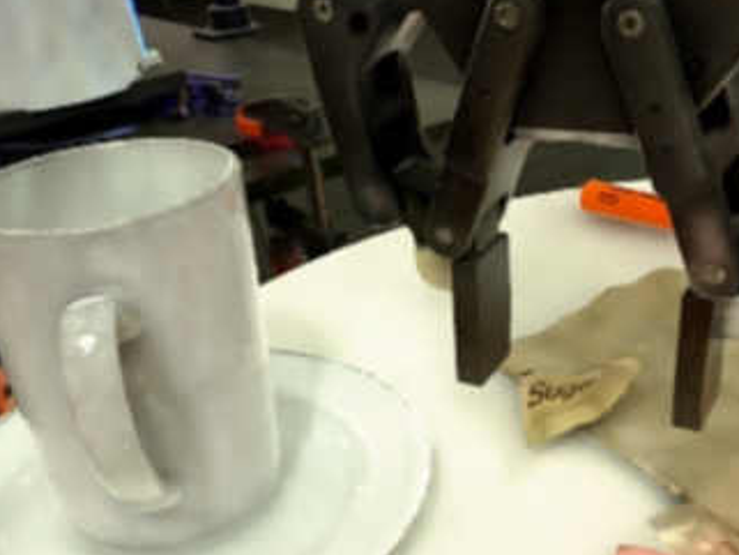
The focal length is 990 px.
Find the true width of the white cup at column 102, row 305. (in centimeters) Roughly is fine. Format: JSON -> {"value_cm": 8}
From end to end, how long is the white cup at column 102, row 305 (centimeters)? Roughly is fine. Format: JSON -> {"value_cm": 15}
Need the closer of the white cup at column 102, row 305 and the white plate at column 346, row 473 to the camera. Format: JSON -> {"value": "white cup"}
